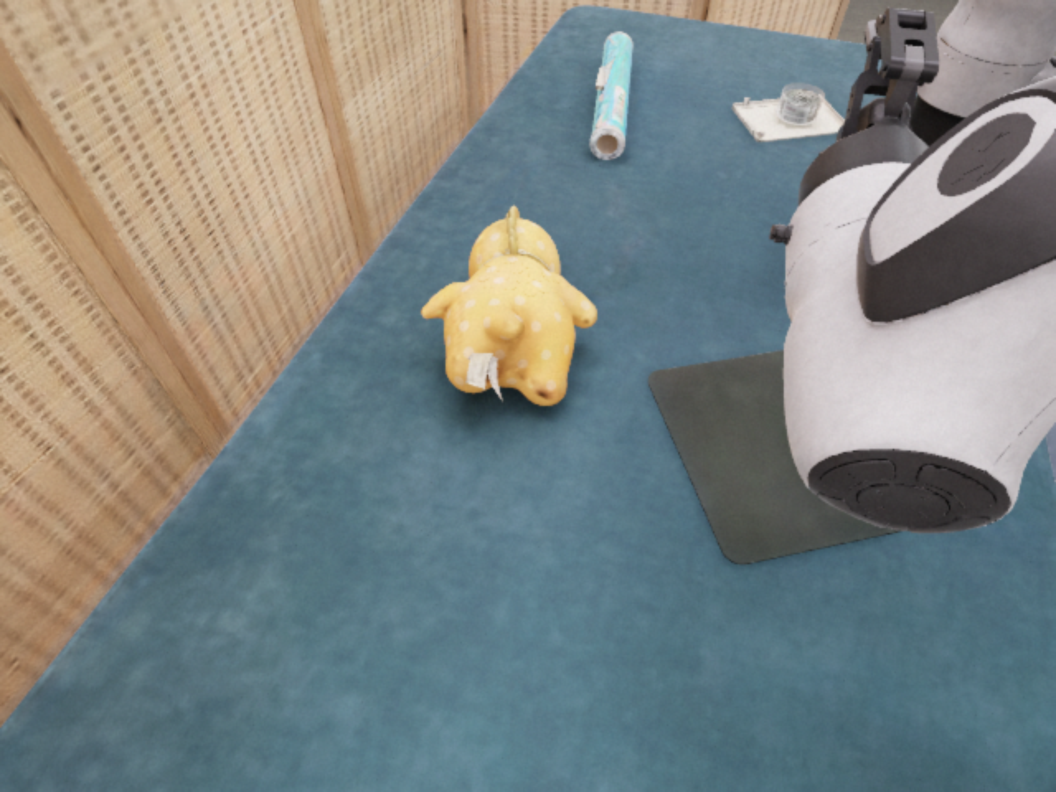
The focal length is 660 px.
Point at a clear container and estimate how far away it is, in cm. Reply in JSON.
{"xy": [789, 116], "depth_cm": 92.8}
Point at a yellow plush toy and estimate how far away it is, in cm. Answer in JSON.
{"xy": [530, 319], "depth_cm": 56.8}
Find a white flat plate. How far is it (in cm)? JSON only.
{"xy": [758, 124], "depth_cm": 94.3}
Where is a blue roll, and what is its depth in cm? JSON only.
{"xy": [612, 122], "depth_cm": 86.0}
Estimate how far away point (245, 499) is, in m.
0.554
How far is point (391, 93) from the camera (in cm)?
123.5
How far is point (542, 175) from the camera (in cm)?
86.2
